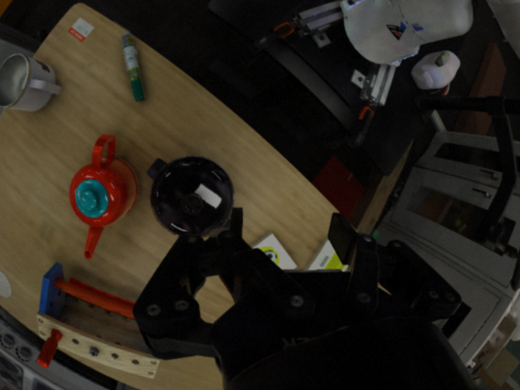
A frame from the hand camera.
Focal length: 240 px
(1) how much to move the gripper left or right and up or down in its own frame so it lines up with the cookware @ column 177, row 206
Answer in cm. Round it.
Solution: 13 centimetres to the left; 5 centimetres down.
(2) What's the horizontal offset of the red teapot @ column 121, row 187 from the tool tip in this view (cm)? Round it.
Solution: 21 centimetres to the left.
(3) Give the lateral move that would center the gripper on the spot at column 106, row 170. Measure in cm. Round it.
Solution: 23 centimetres to the left.
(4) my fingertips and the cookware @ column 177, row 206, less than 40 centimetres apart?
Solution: Yes.
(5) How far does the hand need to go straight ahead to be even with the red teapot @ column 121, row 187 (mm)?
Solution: 137 millimetres.
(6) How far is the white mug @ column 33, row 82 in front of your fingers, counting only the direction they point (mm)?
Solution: 119 millimetres.
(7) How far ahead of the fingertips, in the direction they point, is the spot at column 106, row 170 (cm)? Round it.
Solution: 13 centimetres.
